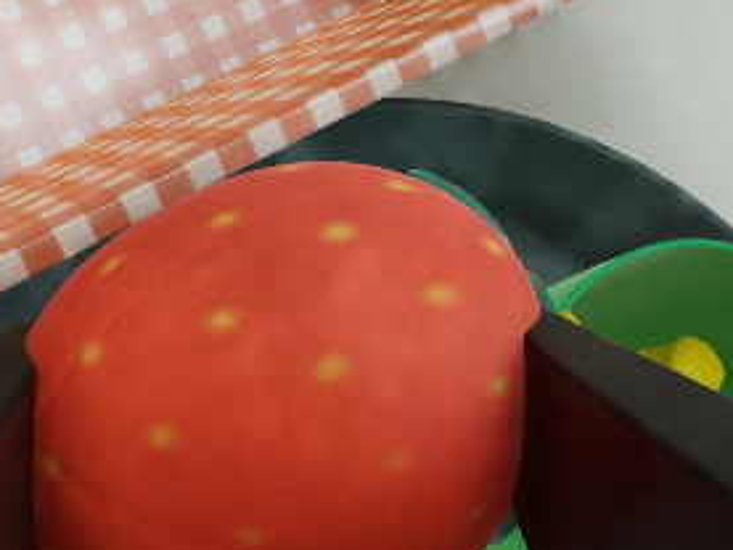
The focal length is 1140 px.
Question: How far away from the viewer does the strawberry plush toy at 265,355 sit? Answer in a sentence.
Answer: The strawberry plush toy at 265,355 appears at a camera distance of 8.9 cm.

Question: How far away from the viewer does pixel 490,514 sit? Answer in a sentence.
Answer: Pixel 490,514 appears at a camera distance of 10.4 cm.

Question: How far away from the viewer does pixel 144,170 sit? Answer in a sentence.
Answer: Pixel 144,170 appears at a camera distance of 16.4 cm.

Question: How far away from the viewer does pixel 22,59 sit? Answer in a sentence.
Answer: Pixel 22,59 appears at a camera distance of 24.3 cm.

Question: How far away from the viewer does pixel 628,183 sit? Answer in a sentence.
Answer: Pixel 628,183 appears at a camera distance of 26.9 cm.

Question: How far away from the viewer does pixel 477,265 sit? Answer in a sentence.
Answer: Pixel 477,265 appears at a camera distance of 10.2 cm.

